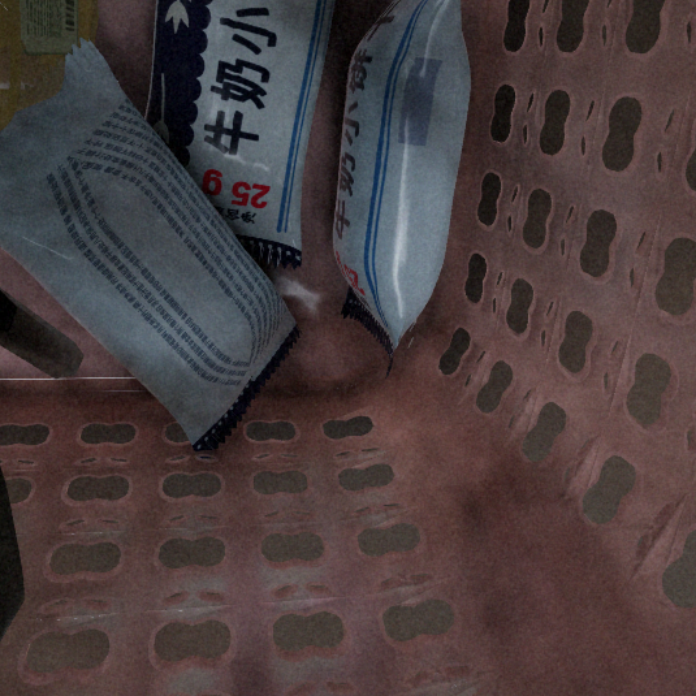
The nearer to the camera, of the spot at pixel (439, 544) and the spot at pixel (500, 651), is the spot at pixel (500, 651).
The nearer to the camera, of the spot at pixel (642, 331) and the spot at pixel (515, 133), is the spot at pixel (642, 331).
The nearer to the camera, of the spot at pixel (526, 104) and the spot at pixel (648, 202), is the spot at pixel (648, 202).
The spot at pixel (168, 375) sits 6.6 in from the camera.
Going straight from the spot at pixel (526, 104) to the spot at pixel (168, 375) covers 4.2 in.
